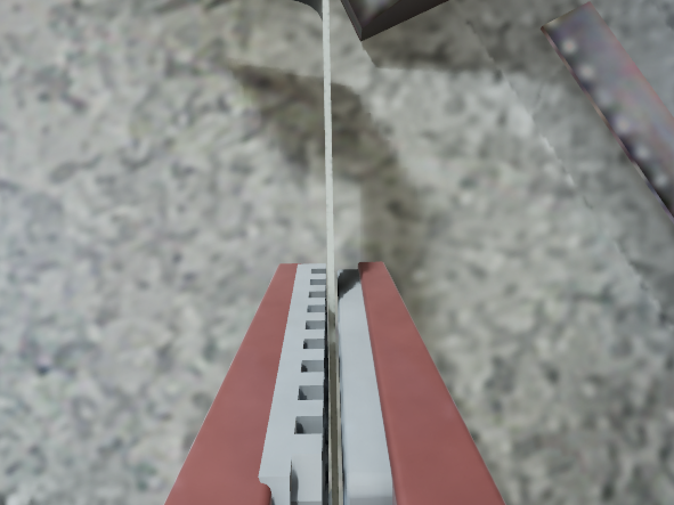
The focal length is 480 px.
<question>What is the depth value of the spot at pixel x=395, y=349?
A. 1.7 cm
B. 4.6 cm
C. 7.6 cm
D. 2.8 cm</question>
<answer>B</answer>
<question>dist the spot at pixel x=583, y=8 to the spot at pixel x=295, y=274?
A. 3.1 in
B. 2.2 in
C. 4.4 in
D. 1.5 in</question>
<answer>A</answer>
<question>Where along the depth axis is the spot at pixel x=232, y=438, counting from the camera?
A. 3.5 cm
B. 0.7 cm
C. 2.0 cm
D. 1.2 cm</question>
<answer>A</answer>
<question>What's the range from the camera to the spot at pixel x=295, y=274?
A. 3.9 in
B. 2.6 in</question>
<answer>B</answer>
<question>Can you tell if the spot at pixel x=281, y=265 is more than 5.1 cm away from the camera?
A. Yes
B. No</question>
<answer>A</answer>
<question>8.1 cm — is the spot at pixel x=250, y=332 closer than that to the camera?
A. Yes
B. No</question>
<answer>A</answer>
